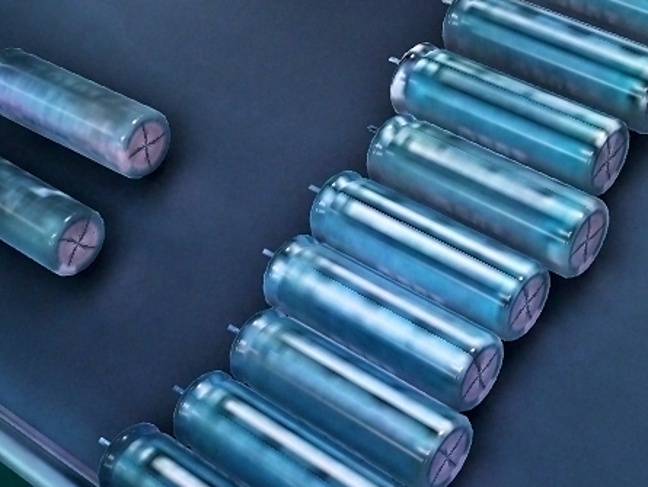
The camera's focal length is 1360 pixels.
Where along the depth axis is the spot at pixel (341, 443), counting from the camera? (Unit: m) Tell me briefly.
The depth is 0.213m.
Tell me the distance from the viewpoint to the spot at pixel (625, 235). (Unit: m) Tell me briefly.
The camera is 0.220m from the spot at pixel (625, 235).
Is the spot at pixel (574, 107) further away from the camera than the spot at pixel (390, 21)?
Nope.
